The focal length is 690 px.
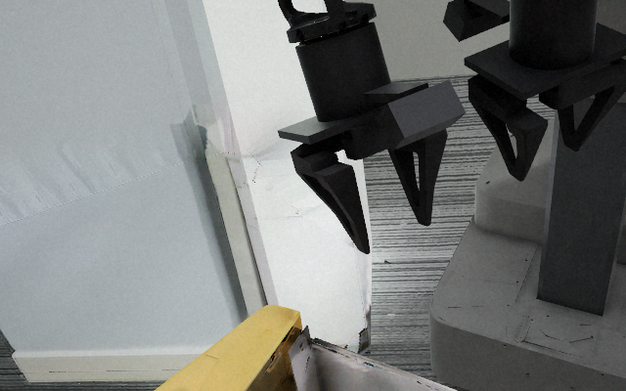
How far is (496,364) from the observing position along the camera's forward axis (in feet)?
4.324

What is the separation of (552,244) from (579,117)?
0.903ft

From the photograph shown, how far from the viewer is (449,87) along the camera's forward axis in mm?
400

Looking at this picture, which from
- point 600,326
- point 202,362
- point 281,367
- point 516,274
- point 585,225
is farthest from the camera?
point 516,274

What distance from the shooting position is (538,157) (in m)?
1.383

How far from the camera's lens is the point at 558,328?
1.272 m

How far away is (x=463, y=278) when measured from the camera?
1402 mm

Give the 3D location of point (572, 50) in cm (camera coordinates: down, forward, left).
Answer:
(-9.7, 46.1, -17.4)

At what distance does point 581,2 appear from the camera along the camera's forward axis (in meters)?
0.441

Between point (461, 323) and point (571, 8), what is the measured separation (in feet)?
3.126

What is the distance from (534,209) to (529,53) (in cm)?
98.4

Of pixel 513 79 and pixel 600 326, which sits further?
pixel 600 326

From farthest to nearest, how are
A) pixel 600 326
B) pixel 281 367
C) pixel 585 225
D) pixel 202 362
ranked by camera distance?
pixel 600 326 → pixel 585 225 → pixel 281 367 → pixel 202 362

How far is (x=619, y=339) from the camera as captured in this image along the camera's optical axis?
1.238 m

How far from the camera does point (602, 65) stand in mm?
475

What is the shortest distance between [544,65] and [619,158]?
67.9cm

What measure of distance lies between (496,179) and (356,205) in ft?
3.341

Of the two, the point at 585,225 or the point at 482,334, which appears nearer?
the point at 585,225

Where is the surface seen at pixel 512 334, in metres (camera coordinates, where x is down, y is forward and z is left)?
(0.259, 1.278, -0.370)

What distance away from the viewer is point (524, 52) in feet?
1.551

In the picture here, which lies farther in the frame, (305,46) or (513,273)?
(513,273)

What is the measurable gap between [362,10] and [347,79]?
4.5 centimetres

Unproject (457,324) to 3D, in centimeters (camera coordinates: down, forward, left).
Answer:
(24.6, 131.3, -27.5)
